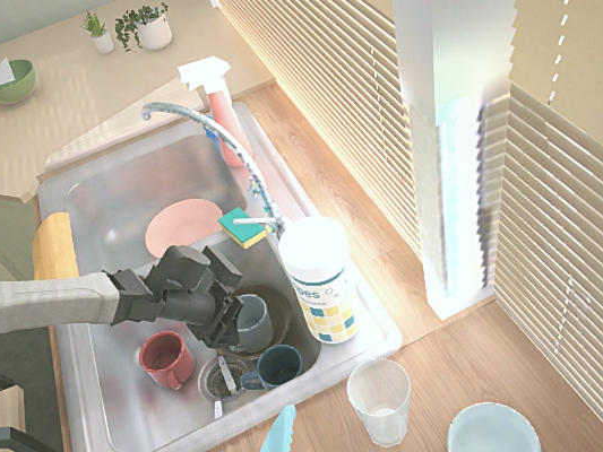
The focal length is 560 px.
<question>Give me the depth of the green bowl located at x=16, y=79. Report lengths in m. Tell me briefly.</question>
<answer>It's 1.723 meters away.</answer>
<question>closer to camera: the point at x=220, y=150 or the clear drinking glass located at x=375, y=389? Tell me briefly.</question>
<answer>It's the clear drinking glass located at x=375, y=389.</answer>
<question>Find the depth of the white container located at x=324, y=252. Report lengths in m. Tell me briefly.</question>
<answer>The camera is 0.790 meters from the white container located at x=324, y=252.</answer>
<question>How far from the camera would you say the yellow cloth located at x=52, y=262 is in m? Tell me briefly.</question>
<answer>Close to 1.188 meters.</answer>
<question>What distance is there between the white container located at x=324, y=252 and the clear drinking glass located at x=375, y=389 in m? Tell me briefly.</question>
<answer>They're about 0.213 meters apart.</answer>
<question>distance from camera to the point at x=577, y=416 in m? Tell me briefly.</question>
<answer>I'd say 0.789 meters.</answer>
<question>the depth at the point at x=41, y=320 in m? Tell me briefly.</question>
<answer>Around 0.758 meters.</answer>
<question>From the camera, how far is the point at x=119, y=183 in m? Tell me briefly.</question>
<answer>About 1.419 meters from the camera.</answer>
